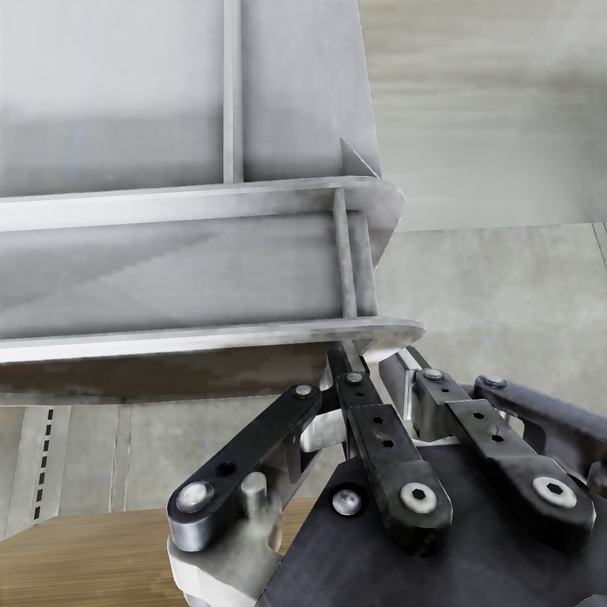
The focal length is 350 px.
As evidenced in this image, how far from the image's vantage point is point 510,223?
0.74 metres

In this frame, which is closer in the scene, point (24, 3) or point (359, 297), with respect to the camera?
point (359, 297)

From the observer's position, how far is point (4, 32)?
14.0cm

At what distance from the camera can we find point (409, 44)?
0.35 metres

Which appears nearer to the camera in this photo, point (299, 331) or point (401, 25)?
point (299, 331)

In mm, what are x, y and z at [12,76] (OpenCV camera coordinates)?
(-112, -87, 134)

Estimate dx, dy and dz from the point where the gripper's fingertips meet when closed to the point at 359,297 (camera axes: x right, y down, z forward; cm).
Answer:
(-1.3, -2.6, -6.3)

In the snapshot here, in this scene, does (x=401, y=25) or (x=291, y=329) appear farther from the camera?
(x=401, y=25)

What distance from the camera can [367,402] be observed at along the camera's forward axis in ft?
0.35

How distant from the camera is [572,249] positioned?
30.59 inches

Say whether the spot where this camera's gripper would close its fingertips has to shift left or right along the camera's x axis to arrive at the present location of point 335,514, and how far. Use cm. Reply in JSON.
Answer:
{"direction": "left", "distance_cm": 2.3}

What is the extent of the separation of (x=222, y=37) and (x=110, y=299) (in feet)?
0.37

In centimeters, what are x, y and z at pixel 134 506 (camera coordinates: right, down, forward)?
(-30.0, 36.0, 61.8)

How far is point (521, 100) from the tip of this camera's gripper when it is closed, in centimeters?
44.9

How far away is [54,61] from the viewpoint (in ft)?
0.45

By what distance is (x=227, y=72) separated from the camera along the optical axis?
0.11 meters

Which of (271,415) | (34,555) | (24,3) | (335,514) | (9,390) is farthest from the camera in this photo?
(34,555)

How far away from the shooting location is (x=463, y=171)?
559mm

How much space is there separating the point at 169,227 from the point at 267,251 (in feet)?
0.11

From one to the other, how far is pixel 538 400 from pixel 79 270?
14.5 centimetres

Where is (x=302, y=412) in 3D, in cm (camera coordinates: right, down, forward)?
(0.0, 3.2, 10.3)

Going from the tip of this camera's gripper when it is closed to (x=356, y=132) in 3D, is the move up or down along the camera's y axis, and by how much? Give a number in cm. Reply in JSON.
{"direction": "up", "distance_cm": 8.5}

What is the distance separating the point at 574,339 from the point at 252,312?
84.5 cm

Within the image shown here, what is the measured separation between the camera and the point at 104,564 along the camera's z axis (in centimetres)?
38.8

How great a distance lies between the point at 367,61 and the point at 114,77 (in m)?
0.32

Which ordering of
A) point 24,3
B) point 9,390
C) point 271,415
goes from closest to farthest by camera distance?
point 271,415
point 24,3
point 9,390
